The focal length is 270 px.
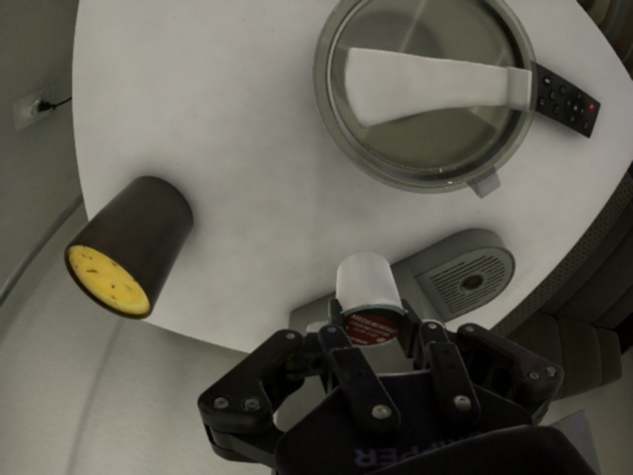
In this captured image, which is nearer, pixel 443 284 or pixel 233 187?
pixel 233 187

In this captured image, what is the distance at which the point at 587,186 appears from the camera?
0.197 m

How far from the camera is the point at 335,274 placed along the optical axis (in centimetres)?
29.0

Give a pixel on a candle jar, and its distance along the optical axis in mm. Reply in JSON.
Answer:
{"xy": [148, 235], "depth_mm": 179}

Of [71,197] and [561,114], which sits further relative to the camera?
[71,197]

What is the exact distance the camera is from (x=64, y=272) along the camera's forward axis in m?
0.539

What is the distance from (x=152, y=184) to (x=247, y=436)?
0.708 feet

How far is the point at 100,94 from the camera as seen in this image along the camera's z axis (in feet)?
0.541

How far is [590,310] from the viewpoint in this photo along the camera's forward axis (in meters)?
0.776

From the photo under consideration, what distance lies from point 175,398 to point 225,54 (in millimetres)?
614

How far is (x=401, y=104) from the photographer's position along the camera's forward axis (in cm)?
8.8

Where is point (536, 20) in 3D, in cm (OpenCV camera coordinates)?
(17.0, -16.8, 11.3)

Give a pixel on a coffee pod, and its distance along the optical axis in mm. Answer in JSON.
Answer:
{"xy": [380, 324], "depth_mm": 146}

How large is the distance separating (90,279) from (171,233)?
8.7cm

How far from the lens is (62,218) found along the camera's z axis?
1.016 ft

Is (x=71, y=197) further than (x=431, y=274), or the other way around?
(x=71, y=197)

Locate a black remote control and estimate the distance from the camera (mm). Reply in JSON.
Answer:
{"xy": [554, 95], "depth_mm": 137}

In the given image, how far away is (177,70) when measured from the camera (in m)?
0.161

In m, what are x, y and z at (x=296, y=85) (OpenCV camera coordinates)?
(-0.014, -0.107, 0.172)

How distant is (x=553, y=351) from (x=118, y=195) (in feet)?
3.803
